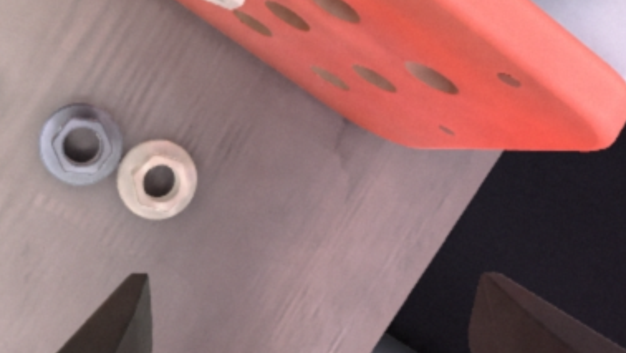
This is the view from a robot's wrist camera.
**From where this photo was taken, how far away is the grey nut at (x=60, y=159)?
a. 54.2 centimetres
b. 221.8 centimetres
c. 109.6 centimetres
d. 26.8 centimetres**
d. 26.8 centimetres

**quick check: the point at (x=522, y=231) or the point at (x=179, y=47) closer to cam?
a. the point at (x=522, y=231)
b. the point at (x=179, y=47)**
b. the point at (x=179, y=47)

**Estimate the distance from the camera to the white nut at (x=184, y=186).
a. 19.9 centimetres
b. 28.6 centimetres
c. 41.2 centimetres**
b. 28.6 centimetres

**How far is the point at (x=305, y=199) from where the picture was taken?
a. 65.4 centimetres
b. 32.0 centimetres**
b. 32.0 centimetres

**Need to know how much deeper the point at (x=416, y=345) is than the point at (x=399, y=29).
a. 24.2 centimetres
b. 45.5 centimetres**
b. 45.5 centimetres

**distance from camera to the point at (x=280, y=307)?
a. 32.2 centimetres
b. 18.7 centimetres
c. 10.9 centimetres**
a. 32.2 centimetres

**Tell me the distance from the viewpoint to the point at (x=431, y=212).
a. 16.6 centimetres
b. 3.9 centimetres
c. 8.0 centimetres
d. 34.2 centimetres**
d. 34.2 centimetres

